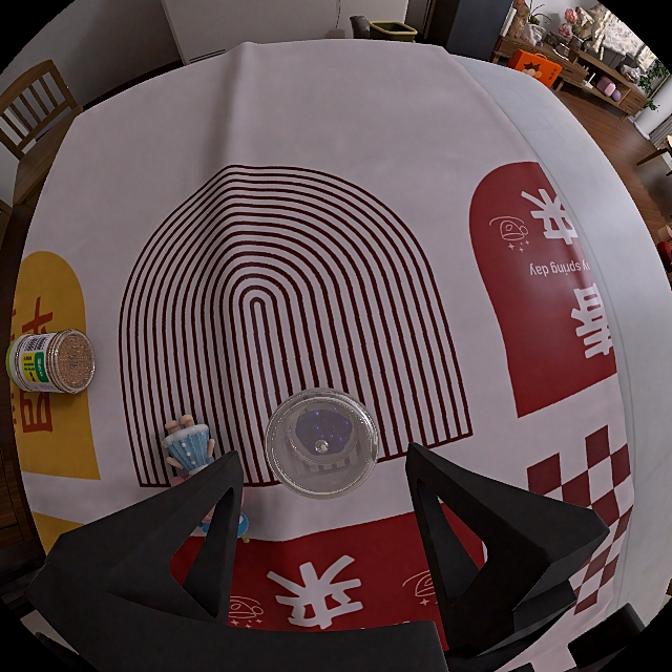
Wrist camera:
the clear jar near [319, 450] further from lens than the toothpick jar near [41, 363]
no

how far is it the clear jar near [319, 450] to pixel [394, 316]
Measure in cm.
about 10.0 cm

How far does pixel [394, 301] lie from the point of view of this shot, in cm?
about 17.3 cm

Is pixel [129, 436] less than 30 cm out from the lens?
yes

